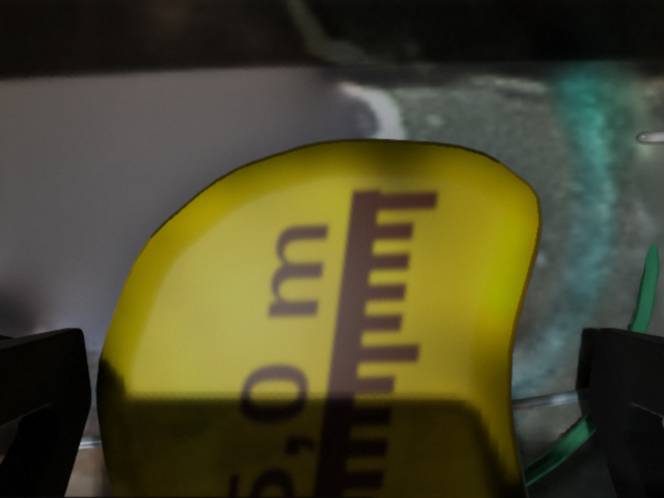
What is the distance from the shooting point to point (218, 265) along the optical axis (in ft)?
0.370

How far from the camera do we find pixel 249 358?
0.365 ft

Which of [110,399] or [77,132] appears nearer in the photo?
[110,399]

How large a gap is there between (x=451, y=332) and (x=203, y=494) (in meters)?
0.044

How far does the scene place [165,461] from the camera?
110 millimetres

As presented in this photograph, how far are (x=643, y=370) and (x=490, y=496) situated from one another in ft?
0.093

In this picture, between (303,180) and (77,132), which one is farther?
(77,132)

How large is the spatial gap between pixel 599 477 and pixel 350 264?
78 millimetres

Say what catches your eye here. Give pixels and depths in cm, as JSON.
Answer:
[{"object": "thin metal rod", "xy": [516, 407], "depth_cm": 14.7}, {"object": "green wire", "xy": [584, 426], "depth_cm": 14.3}]

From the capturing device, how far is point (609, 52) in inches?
5.93

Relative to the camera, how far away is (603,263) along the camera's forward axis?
150mm

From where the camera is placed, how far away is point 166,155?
0.492 feet

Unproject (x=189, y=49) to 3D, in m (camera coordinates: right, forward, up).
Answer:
(-0.029, 0.150, 0.041)

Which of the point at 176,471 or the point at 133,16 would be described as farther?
the point at 133,16

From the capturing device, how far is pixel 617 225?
0.150 metres

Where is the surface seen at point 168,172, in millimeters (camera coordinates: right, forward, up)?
(-33, 150, 15)

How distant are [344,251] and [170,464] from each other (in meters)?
0.041

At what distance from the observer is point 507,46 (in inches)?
5.93
